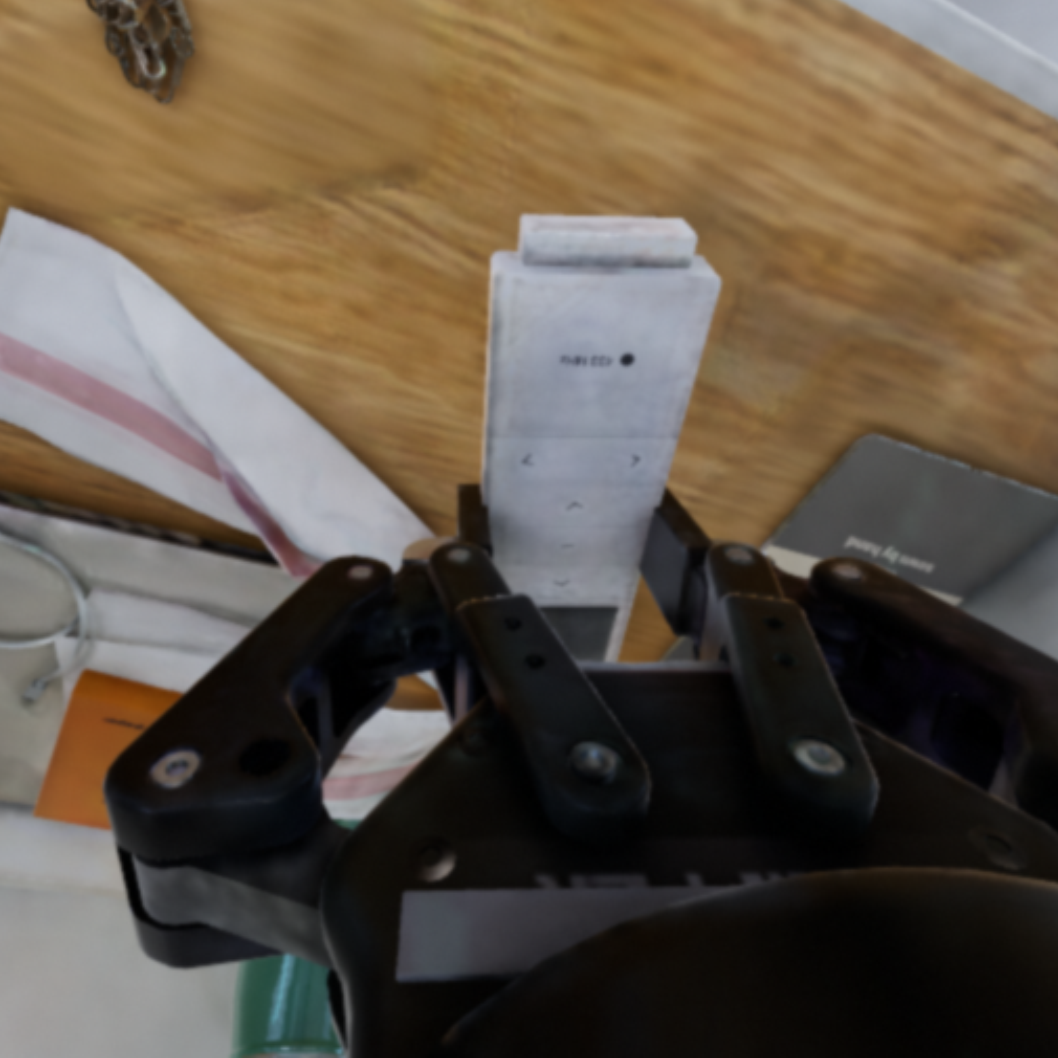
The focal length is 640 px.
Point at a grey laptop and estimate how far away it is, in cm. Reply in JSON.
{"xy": [212, 589], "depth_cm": 32.5}
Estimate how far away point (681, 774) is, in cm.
7.8
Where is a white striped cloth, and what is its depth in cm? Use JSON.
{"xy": [89, 311], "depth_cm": 24.1}
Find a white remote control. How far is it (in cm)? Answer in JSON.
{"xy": [612, 346], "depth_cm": 12.8}
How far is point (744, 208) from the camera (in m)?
0.229
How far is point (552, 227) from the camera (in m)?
0.118
